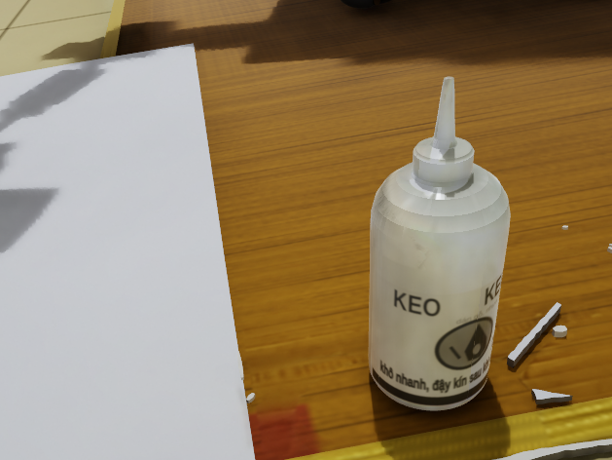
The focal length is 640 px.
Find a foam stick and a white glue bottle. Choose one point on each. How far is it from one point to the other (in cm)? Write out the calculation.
Foam stick: at (541, 328), depth ~ 30.5 cm
White glue bottle: at (451, 268), depth ~ 23.7 cm
Offset across the image ~ 7.3 cm
Depth offset = 30.5 - 23.7 = 6.8 cm
Straight-line distance = sqrt(offset across the image**2 + depth offset**2) = sqrt(7.3**2 + 6.8**2) = 10.0 cm
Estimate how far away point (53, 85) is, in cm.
72.7
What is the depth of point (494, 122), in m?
0.509
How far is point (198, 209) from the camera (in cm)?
44.4
